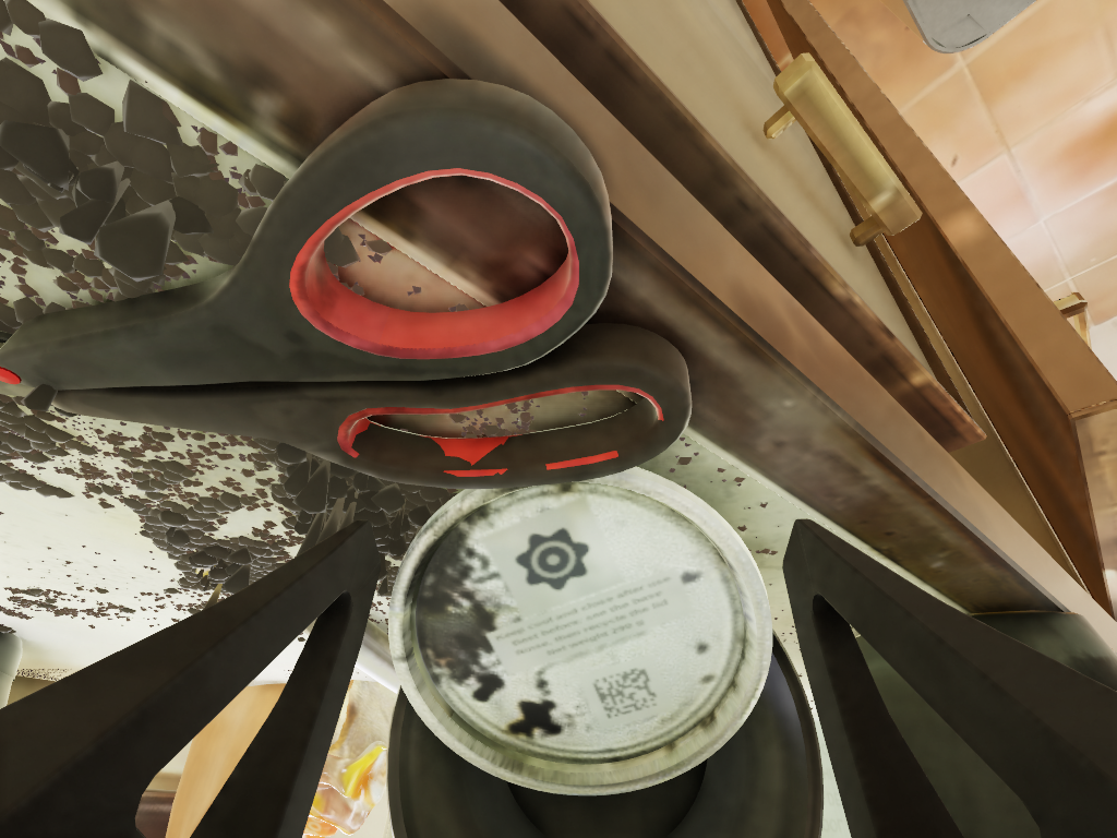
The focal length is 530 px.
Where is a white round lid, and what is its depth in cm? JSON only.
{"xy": [622, 612], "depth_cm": 12.9}
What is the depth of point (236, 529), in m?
0.163
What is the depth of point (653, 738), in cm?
13.9
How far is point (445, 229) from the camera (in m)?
0.077
